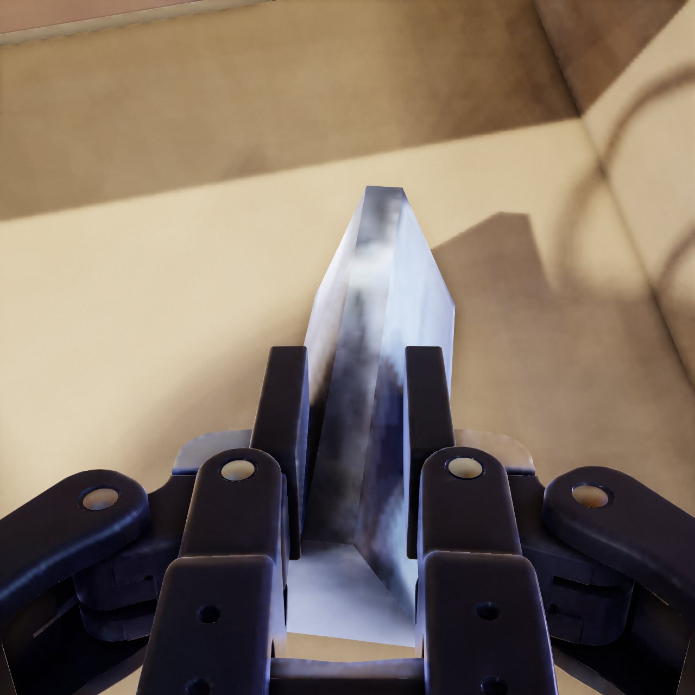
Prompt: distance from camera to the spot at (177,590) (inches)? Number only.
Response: 3.1

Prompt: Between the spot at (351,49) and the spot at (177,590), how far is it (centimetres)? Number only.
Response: 21.7

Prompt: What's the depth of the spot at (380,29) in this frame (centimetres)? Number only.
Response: 25.9

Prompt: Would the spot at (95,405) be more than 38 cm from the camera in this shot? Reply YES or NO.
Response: NO

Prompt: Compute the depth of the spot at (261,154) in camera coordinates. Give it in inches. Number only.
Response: 9.4

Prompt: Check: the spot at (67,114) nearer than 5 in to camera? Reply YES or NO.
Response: NO

